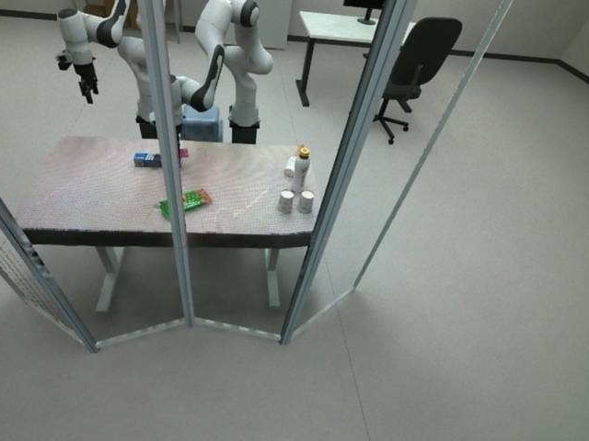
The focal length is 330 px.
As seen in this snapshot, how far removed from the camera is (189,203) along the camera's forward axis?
136.1 cm

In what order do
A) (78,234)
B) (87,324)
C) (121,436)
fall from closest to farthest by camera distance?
(78,234), (121,436), (87,324)

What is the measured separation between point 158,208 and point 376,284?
4.696 feet

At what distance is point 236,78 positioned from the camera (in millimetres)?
1674

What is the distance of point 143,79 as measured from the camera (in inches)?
62.70

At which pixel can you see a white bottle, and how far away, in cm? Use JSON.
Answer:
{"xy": [304, 163], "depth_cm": 142.9}

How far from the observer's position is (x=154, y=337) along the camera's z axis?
168.8cm

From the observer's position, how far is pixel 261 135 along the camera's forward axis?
3.13m

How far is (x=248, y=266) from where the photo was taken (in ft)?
6.84

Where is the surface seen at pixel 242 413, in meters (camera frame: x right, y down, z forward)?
(-0.243, 0.898, 1.524)

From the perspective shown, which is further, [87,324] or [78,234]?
[87,324]

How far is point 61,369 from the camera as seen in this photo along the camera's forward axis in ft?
4.96

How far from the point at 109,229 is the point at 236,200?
51.6cm

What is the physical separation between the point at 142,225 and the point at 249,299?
86.2 cm

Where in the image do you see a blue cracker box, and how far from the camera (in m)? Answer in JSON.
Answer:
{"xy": [155, 161], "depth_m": 1.490}

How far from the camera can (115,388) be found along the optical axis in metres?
1.50

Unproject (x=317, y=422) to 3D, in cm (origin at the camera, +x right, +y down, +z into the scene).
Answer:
(10.7, 94.3, 155.7)

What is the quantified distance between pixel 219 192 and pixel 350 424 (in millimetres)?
1244

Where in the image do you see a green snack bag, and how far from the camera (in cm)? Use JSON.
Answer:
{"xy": [202, 197], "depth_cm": 140.2}

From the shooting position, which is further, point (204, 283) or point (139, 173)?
point (204, 283)
